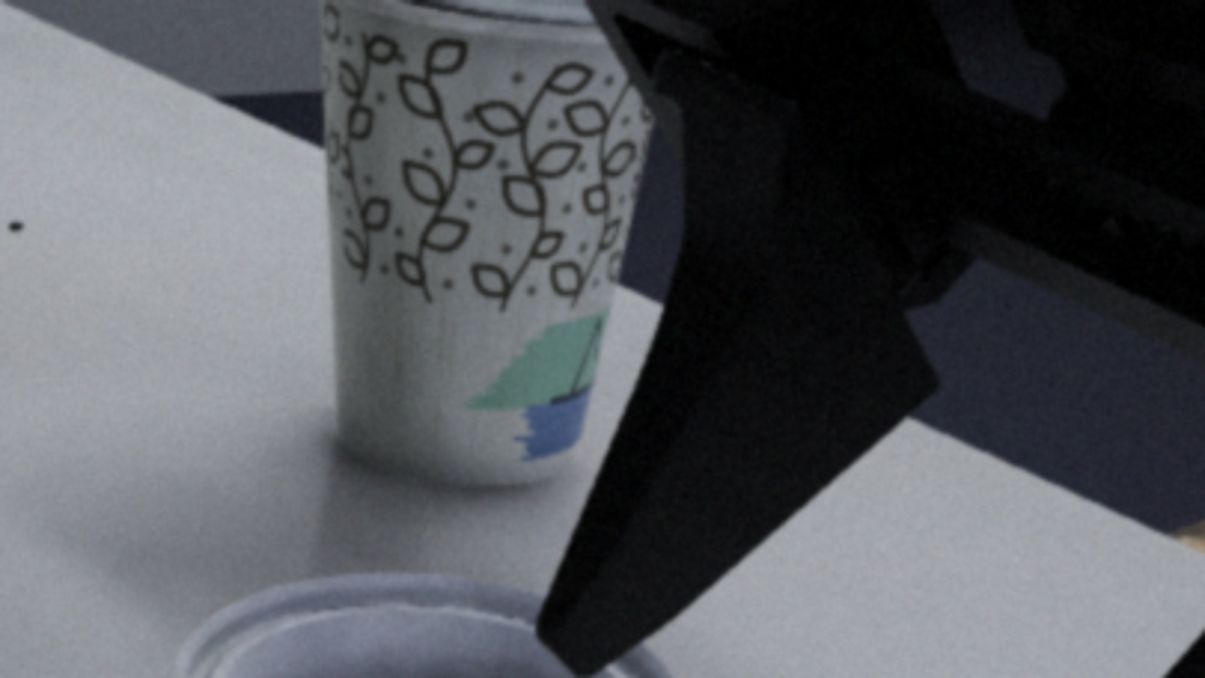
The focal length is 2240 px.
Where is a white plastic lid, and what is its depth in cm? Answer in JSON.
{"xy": [364, 676], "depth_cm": 44.3}
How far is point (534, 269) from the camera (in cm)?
51.6
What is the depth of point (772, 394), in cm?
29.5
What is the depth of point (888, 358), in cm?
31.2
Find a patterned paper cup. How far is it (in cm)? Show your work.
Location: (474, 316)
Edge pixels: (330, 242), (624, 242)
Apparent size = 624 − 330 = 294 px
True size ≈ 6.9 cm
Distance from the camera = focal length × true size / apparent size = 2240 × 6.9 / 294 = 52.6 cm
